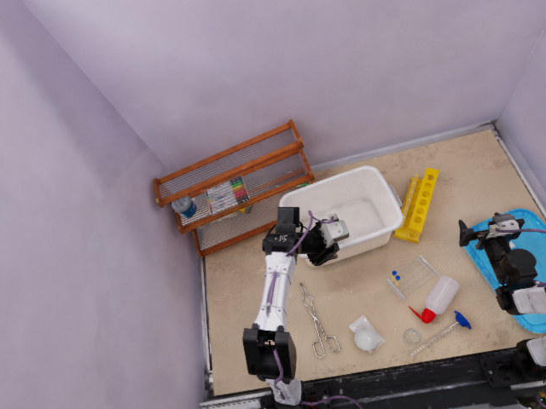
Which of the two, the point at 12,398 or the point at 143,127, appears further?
the point at 143,127

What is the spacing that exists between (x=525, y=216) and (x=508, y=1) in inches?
24.56

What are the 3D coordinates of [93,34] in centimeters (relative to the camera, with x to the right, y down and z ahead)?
(-41.3, -39.1, 80.7)

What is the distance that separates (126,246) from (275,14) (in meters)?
0.670

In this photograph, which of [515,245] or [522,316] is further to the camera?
[515,245]

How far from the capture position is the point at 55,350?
594 mm

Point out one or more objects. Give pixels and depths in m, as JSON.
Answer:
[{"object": "clear plastic rack", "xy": [419, 258], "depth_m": 1.129}, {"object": "wooden shelf rack", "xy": [268, 176], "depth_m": 1.234}, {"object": "clear graduated cylinder", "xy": [447, 331], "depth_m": 1.025}, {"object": "white wash bottle", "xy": [443, 294], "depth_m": 1.046}]

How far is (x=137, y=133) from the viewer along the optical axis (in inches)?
43.39

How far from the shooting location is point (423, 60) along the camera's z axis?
1.044 meters

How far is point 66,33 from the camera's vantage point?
2.604 feet

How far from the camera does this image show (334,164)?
139.6 cm

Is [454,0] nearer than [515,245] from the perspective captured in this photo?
Yes

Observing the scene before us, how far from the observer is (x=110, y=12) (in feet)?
2.529

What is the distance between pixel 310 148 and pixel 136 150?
0.603 metres

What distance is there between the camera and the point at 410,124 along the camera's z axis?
1293 millimetres

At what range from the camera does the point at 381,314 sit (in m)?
1.106

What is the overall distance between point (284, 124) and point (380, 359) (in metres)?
0.757

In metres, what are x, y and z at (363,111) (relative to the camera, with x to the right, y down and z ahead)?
(0.296, -0.306, 1.189)
